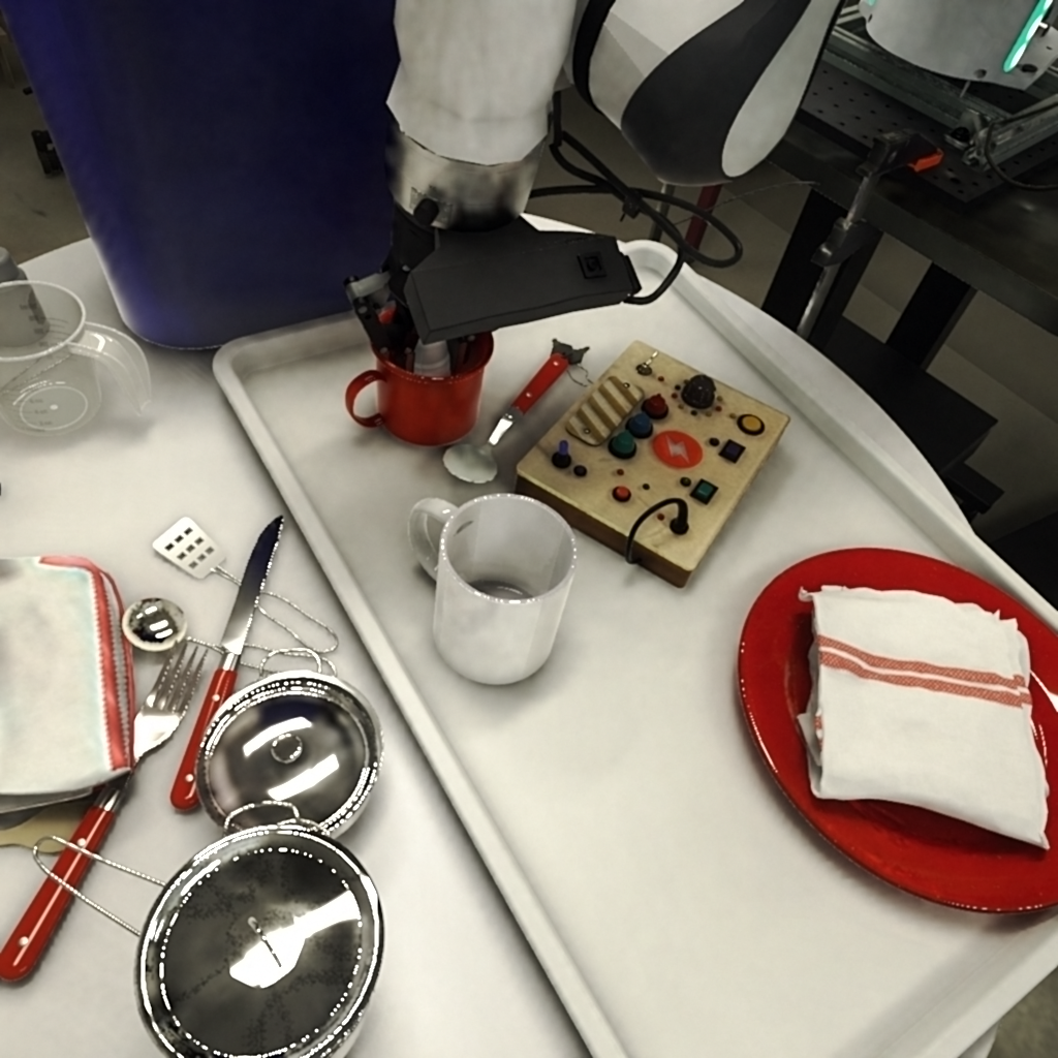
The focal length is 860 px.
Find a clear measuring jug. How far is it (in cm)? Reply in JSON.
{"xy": [49, 352], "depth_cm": 57.0}
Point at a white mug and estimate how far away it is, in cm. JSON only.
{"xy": [477, 573], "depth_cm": 58.3}
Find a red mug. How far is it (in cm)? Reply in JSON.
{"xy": [418, 406], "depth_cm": 63.2}
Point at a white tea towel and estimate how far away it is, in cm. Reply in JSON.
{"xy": [932, 668], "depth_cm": 54.7}
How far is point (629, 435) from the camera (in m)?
0.650
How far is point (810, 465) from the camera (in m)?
0.716
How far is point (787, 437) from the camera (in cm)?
73.4
